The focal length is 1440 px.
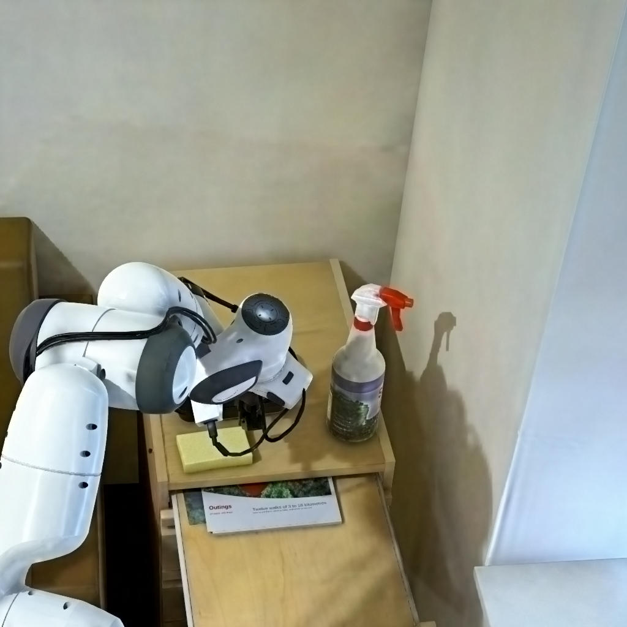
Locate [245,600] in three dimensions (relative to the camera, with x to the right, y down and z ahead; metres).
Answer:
(-0.104, 0.436, 2.181)

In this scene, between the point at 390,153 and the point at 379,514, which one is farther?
the point at 390,153

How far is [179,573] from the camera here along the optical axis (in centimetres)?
243.0

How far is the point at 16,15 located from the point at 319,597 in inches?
41.18

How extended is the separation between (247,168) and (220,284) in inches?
9.05

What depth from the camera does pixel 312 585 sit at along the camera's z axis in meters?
2.211

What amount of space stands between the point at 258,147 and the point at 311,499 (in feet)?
2.118

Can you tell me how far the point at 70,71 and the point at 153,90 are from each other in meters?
0.144

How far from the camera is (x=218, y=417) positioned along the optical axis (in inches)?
83.03

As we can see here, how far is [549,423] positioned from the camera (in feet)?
6.459

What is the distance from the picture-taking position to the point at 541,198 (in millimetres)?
1849

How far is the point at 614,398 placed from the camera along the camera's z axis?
1.953 metres

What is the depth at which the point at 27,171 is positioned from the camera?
2527mm

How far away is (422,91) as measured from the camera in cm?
249.7

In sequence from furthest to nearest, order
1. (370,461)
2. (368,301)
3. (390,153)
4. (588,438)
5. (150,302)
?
1. (390,153)
2. (370,461)
3. (368,301)
4. (588,438)
5. (150,302)

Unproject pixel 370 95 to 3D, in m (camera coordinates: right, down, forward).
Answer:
(0.100, -0.381, 2.516)
